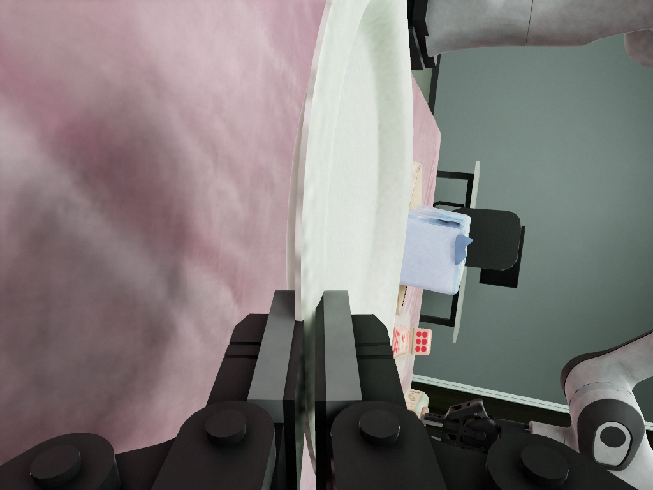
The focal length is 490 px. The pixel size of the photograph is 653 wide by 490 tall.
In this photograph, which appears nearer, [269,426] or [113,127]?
[269,426]

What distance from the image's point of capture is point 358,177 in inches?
7.73

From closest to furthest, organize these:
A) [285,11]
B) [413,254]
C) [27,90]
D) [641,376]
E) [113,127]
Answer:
[27,90] → [113,127] → [285,11] → [413,254] → [641,376]

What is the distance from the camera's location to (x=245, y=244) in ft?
0.921

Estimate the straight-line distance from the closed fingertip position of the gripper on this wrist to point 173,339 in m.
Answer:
0.143

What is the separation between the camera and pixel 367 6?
6.02 inches

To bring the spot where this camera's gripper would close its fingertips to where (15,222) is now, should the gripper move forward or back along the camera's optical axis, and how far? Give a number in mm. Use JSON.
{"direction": "forward", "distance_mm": 42}

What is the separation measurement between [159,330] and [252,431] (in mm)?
166

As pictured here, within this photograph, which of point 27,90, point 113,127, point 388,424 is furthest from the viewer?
point 113,127

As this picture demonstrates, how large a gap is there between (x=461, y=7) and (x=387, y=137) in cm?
55.7

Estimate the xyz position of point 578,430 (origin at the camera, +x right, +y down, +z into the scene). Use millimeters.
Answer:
(374, 277, 733)

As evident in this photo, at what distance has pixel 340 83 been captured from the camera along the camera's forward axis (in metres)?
0.102

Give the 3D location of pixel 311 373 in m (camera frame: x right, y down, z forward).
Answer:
(-0.003, 0.025, 0.095)

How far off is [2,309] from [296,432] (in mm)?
113

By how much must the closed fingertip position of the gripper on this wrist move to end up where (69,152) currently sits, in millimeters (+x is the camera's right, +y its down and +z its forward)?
(-78, -50, 55)

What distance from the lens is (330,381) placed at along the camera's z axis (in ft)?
0.238

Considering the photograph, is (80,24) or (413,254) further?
(413,254)

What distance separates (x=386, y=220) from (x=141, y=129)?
118 mm

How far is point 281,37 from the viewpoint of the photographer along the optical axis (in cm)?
29.2

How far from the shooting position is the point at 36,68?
0.466ft

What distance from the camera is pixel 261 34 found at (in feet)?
0.877

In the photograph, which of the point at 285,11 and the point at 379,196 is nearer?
the point at 379,196

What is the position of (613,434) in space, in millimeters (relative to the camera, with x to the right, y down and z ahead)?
(409, 270, 703)

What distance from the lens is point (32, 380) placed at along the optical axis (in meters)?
0.154

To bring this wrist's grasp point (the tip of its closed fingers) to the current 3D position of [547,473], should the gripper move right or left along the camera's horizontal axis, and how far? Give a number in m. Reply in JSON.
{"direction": "right", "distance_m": 0.027}

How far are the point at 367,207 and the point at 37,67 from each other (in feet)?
0.443

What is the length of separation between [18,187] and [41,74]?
0.111 feet
